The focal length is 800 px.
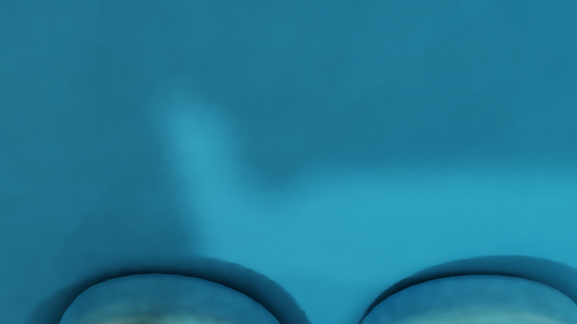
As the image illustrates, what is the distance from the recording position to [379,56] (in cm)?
8.0

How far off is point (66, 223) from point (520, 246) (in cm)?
5.4

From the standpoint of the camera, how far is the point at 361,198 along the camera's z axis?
0.092m

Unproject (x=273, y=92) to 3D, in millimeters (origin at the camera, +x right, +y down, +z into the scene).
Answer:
(-2, -7, 83)

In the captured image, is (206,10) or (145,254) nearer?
(206,10)

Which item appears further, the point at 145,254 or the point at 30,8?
the point at 145,254

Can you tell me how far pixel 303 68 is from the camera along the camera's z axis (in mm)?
81

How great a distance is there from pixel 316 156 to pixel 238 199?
0.036ft

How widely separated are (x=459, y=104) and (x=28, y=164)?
4.8 cm

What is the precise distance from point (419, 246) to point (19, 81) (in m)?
0.049

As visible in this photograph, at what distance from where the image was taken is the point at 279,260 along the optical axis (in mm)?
99

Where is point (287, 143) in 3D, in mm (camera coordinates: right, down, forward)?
(0, -2, 87)

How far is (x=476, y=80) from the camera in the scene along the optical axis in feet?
0.266

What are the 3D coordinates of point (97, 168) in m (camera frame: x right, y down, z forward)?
(-0.021, 0.001, 0.091)

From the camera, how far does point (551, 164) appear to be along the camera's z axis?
0.088m

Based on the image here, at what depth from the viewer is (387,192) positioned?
9.1 centimetres

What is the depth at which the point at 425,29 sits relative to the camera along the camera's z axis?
0.255ft

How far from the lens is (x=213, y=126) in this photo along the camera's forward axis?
86 millimetres

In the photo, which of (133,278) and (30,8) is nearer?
(30,8)
